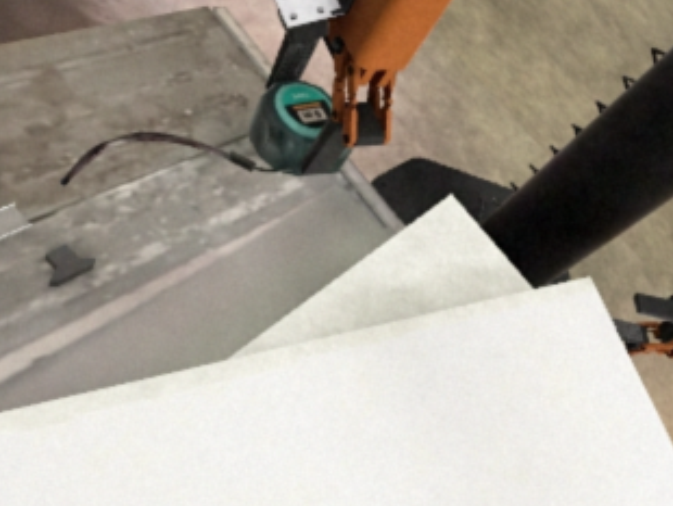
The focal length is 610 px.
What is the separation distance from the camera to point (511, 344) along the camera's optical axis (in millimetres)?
530

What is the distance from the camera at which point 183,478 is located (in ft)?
1.259

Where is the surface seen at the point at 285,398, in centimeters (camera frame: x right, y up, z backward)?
(-3.0, -10.2, -43.1)

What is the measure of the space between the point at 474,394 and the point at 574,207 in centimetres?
44.6

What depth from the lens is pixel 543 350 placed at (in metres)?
0.541

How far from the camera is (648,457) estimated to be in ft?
1.726

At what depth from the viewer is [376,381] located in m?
0.463

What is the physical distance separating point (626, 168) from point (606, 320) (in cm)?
25.7

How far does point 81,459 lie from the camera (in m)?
0.372

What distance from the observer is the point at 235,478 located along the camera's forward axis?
0.394 m

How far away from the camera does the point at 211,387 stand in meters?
0.418

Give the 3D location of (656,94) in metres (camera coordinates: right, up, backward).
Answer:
(0.392, 0.191, -0.699)

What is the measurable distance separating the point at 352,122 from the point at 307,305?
0.161 m

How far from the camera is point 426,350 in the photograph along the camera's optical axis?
1.618 ft

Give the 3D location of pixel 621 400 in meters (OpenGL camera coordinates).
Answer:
(0.280, -0.144, -0.548)
